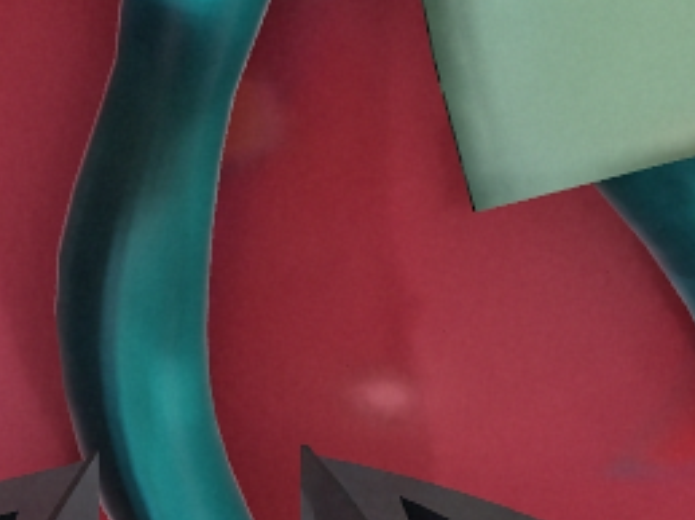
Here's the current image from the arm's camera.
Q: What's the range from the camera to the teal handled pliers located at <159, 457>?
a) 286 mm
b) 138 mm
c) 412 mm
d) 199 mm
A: d
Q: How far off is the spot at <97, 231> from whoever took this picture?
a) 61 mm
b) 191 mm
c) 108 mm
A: b
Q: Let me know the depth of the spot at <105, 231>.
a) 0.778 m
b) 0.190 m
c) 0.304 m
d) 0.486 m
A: b
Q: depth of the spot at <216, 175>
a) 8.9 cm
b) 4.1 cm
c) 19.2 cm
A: c
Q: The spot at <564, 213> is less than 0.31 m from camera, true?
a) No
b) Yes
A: b
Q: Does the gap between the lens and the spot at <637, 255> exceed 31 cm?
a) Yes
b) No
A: b
